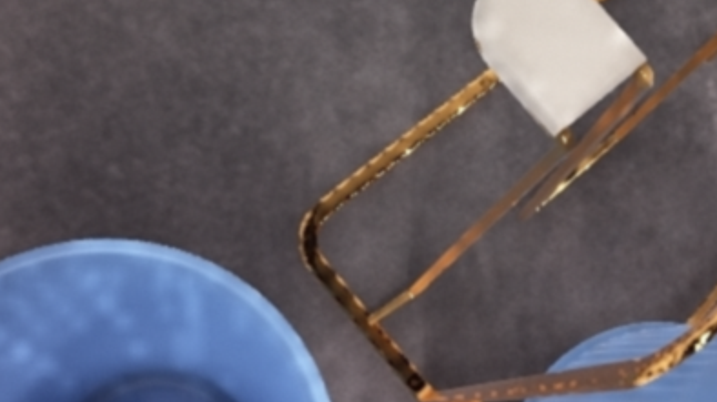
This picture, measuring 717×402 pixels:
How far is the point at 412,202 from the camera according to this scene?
0.318m

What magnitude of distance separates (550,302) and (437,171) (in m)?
0.051

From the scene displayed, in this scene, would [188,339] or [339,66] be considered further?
[339,66]

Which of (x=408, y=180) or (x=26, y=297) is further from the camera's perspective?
(x=408, y=180)

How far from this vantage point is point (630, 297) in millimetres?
316

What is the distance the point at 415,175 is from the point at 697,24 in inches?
4.15

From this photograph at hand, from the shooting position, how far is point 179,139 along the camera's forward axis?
0.318 meters

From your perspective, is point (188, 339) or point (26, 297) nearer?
point (26, 297)

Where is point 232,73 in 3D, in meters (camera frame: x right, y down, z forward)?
(-0.037, -0.037, 0.323)

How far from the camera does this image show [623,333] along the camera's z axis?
26.5 centimetres

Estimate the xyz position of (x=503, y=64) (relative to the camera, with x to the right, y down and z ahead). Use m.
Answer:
(0.023, -0.022, 0.173)

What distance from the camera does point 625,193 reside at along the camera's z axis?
324 mm

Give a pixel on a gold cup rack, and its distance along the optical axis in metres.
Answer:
(568,68), 0.172 metres

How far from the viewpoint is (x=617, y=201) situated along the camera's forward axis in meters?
0.323

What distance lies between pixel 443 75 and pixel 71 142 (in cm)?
10.9

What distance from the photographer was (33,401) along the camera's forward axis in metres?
0.265

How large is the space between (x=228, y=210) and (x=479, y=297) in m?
0.076

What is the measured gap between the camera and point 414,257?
1.032 ft
